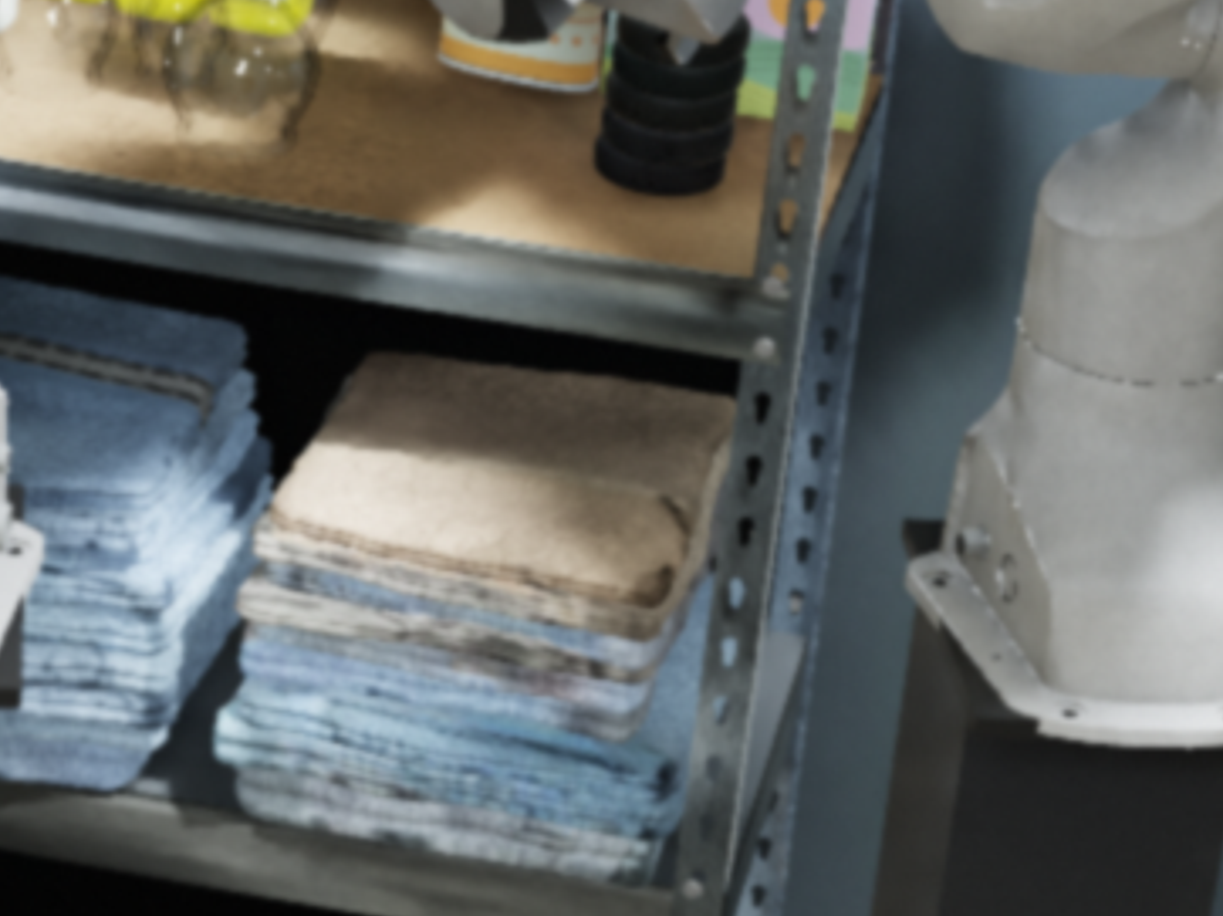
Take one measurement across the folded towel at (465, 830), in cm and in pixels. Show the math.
Real span ≈ 26.1 cm
Opposite edges: (237, 790), (655, 865)
Span in the image = √((655 - 237)² + (865 - 790)²) = 425 px
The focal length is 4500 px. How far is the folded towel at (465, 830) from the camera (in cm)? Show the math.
Distance from the camera = focal length × real span / span in the image = 4500 × 26.1 / 425 = 276.4 cm
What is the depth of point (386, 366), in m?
2.818
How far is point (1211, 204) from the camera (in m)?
2.092
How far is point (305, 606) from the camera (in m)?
2.630
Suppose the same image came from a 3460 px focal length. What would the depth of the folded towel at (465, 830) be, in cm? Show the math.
Distance from the camera = focal length × real span / span in the image = 3460 × 26.1 / 425 = 212.5 cm
